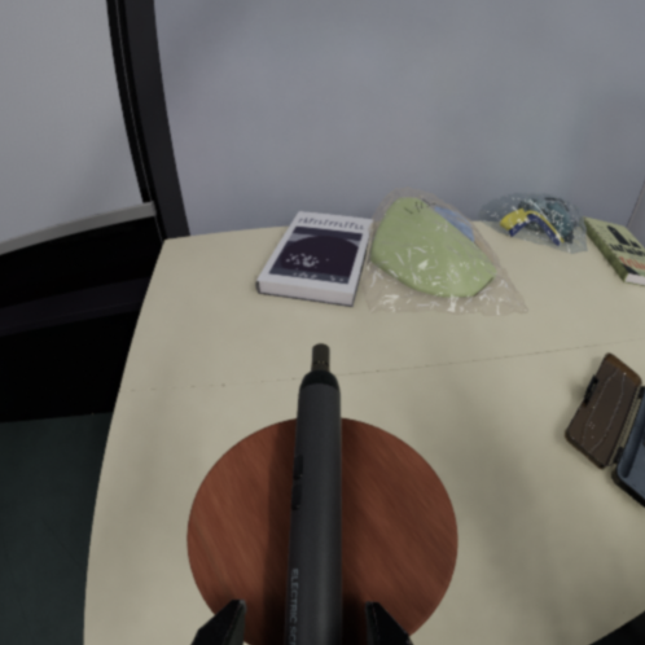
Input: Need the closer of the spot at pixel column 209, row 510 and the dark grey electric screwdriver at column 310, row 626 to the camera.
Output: the dark grey electric screwdriver at column 310, row 626
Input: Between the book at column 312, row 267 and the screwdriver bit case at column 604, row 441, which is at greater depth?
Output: the book
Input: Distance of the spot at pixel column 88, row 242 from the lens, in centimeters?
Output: roughly 84.9 cm
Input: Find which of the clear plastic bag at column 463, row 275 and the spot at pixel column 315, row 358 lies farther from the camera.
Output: the clear plastic bag at column 463, row 275
